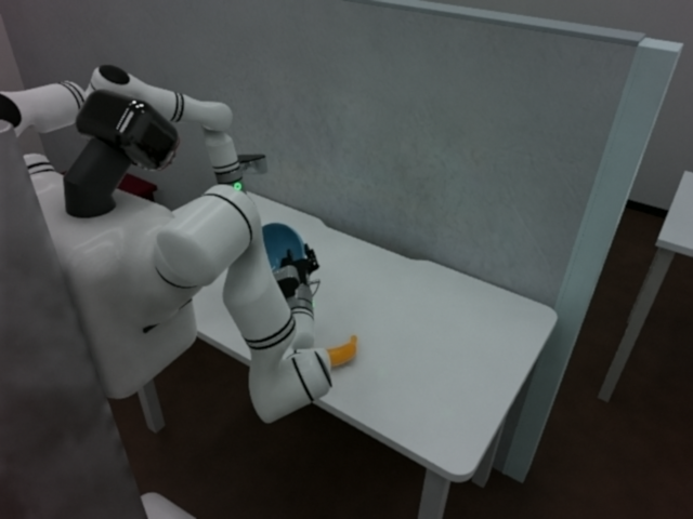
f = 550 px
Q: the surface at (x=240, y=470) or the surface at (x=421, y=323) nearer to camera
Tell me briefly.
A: The surface at (x=421, y=323).
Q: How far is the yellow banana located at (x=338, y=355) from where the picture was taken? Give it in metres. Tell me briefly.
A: Depth: 1.24 metres.
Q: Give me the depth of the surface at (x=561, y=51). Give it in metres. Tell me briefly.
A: It's roughly 1.15 metres from the lens.
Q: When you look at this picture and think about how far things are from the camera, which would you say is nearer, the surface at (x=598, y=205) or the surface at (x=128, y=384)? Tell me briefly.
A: I'd say the surface at (x=128, y=384).
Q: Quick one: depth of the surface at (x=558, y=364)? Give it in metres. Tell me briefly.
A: 1.54 metres or so.
